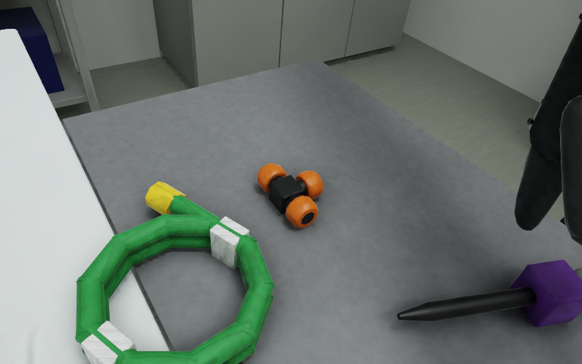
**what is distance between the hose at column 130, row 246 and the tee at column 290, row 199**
Just about 0.091 metres.

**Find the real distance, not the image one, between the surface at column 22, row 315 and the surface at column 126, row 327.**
0.049 metres

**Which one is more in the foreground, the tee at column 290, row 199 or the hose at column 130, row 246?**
Should be the hose.

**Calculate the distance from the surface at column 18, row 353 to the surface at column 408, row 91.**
Close to 1.954 metres.

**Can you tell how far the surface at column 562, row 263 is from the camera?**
It's 0.205 metres away.

